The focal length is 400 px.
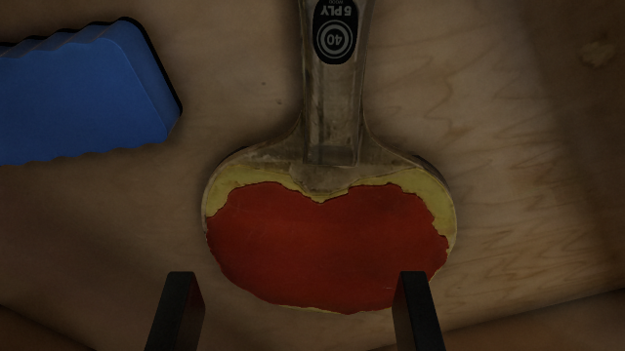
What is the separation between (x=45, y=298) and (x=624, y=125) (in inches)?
16.49

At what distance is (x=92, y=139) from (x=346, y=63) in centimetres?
12.4

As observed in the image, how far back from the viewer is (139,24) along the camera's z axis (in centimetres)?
17.0

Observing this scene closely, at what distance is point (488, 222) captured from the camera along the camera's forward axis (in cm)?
23.8

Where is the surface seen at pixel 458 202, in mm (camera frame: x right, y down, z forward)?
(84, 15, 229)

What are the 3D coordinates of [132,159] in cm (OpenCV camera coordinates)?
(-10.1, -0.9, 22.4)

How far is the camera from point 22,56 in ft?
0.528

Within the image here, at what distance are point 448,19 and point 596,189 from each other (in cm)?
13.3

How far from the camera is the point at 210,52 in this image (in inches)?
7.02

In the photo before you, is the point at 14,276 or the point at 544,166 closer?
the point at 544,166

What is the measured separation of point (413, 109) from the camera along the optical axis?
19.1 cm

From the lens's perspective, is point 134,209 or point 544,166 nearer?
point 544,166

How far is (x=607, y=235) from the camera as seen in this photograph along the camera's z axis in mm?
239

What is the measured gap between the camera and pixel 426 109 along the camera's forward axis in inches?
7.49

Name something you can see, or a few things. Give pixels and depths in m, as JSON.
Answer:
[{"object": "table tennis racket", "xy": [326, 232], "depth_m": 0.234}, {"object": "blue eraser", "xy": [55, 110], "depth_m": 0.177}]

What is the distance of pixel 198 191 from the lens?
0.778 feet

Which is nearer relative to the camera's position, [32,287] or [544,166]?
[544,166]

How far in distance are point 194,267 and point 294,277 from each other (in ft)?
0.248
